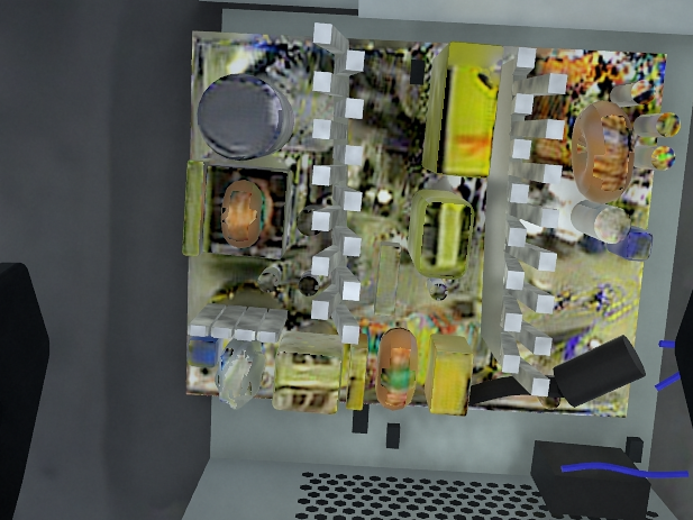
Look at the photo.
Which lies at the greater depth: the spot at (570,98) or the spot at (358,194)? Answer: The farther one is the spot at (570,98).
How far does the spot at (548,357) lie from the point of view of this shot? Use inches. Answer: The depth is 9.6 inches.
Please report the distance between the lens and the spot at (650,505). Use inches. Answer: That's 9.3 inches.
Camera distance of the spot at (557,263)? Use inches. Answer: 9.4 inches or so.
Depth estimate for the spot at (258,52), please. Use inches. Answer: 9.1 inches from the camera.
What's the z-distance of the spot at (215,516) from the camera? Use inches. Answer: Roughly 8.4 inches from the viewpoint.
